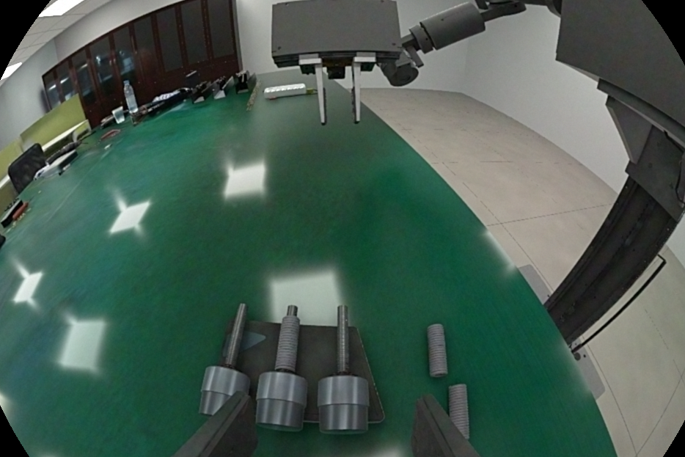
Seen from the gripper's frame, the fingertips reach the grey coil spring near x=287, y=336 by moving 3.6 cm left, 0.6 cm up and 9.3 cm forward.
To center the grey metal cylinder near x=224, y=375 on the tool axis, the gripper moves 7.2 cm left and 1.4 cm down.
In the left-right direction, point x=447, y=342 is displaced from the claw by 9.0 cm right.
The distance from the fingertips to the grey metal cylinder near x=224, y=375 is 9.5 cm.
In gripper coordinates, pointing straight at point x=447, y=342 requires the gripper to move down.
